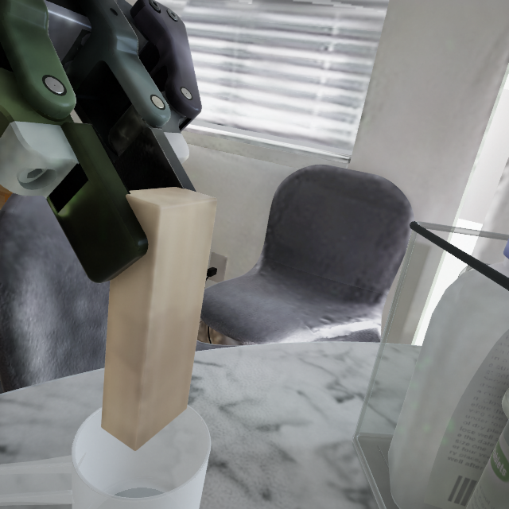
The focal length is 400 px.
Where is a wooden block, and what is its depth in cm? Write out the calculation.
Position in the image: (156, 396)
Opposite edges: (133, 449), (171, 186)
Apparent size = sqrt((171 - 133)^2 + (449 - 186)^2) = 266 px
Real size ≈ 7.8 cm
Distance = focal length * real size / apparent size = 400 * 7.8 / 266 = 11.7 cm
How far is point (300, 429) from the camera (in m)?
0.224
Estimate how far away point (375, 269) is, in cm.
113.2
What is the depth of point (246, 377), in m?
0.260
